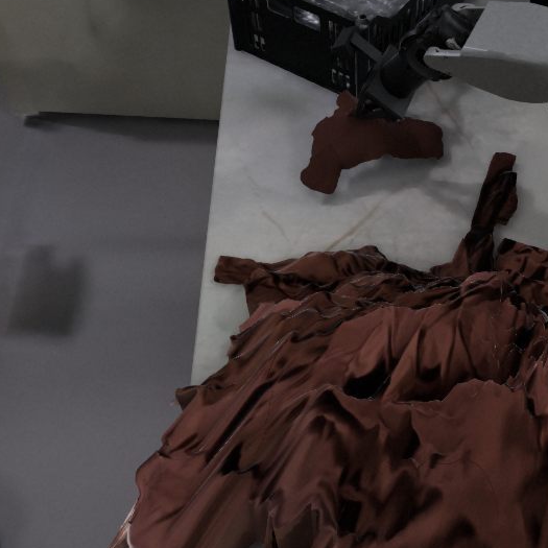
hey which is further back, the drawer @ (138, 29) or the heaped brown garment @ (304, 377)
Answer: the drawer
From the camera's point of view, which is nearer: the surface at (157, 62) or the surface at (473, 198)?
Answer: the surface at (473, 198)
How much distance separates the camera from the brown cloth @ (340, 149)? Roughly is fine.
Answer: 1.4 meters
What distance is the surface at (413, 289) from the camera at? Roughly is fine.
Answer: 1.2 meters
